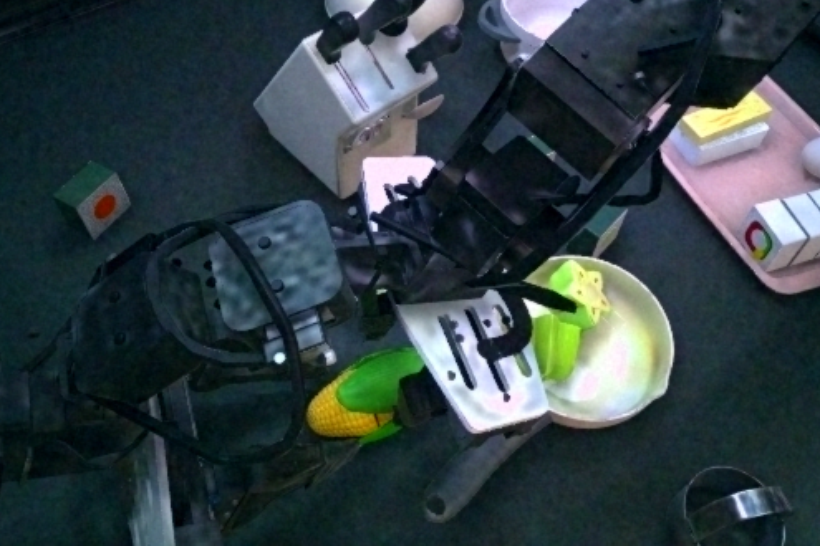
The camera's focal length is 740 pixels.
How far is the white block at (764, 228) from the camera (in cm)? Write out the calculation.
Real size: about 4.6 cm
Edge pixels: (751, 210), (789, 261)
Apparent size = sqrt((789 - 751)^2 + (261 - 210)^2) = 64 px
Depth = focal length * real size / apparent size = 740 * 4.6 / 64 = 53.2 cm
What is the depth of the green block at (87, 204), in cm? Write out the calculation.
Real size: about 4.6 cm
Edge pixels: (68, 222), (118, 177)
Apparent size = sqrt((118 - 68)^2 + (222 - 177)^2) = 67 px
Depth = focal length * real size / apparent size = 740 * 4.6 / 67 = 50.8 cm
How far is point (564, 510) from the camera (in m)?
0.428
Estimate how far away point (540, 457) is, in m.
0.446
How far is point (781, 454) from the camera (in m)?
0.460
